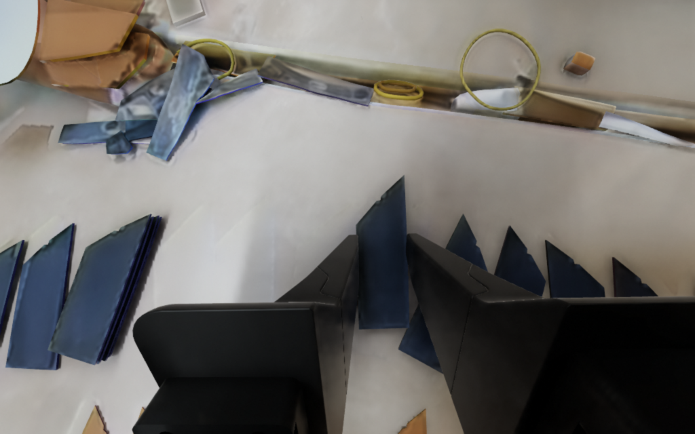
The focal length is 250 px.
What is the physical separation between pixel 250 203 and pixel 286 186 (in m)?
0.019

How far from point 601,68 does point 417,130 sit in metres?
0.093

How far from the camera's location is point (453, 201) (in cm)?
11.8

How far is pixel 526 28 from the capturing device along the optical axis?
123mm

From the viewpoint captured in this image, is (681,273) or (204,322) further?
(681,273)

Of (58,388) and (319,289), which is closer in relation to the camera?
(319,289)

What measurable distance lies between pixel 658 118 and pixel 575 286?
0.317 ft

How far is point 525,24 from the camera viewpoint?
0.123m

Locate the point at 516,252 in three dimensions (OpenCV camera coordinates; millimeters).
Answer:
(76, 16, 113)

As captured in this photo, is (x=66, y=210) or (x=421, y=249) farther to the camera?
(x=66, y=210)

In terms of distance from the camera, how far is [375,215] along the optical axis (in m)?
0.114

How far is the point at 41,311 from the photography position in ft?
0.387

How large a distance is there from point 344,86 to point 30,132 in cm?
15.9

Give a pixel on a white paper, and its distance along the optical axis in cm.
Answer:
(613, 121), 11.7 cm

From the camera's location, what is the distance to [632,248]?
0.114 meters

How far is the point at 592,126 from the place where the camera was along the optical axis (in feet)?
0.387

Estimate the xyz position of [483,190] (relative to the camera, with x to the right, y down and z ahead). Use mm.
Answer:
(63, -13, 118)

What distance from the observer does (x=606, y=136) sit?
11.8 centimetres
